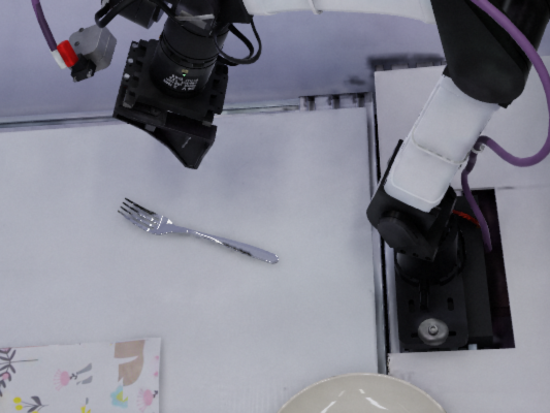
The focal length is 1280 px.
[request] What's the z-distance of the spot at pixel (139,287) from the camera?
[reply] 139 centimeters
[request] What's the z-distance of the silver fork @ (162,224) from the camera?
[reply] 144 centimeters
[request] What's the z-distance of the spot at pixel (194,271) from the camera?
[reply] 140 centimeters
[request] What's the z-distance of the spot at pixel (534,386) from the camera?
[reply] 126 centimeters
